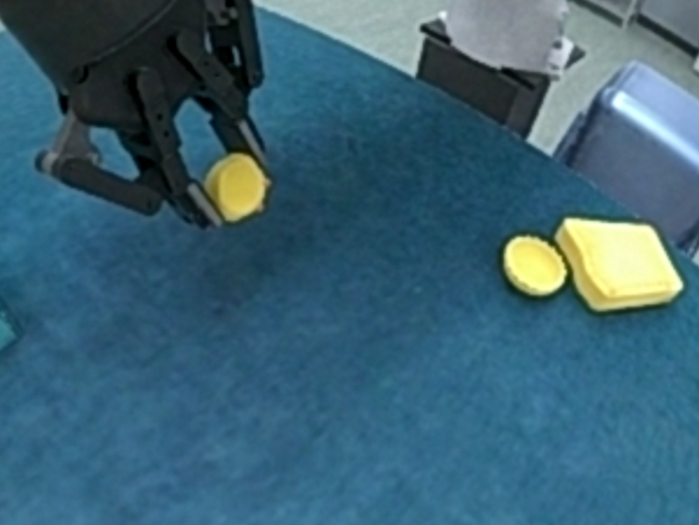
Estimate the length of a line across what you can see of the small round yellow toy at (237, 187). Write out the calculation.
Physical size ~ 3.3 cm
Endpoints: (219, 162), (255, 211)
Size in pixels = sqrt((255 - 219)**2 + (211 - 162)**2) = 61 px
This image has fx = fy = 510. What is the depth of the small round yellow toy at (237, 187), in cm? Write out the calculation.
Distance = focal length * physical size / size in pixels = 510 * 3.3 / 61 = 27.6 cm
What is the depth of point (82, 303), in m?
0.323
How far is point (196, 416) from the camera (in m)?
0.282
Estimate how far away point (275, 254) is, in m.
0.354
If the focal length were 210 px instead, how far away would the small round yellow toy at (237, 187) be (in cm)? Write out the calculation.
Distance = focal length * physical size / size in pixels = 210 * 3.3 / 61 = 11.4 cm
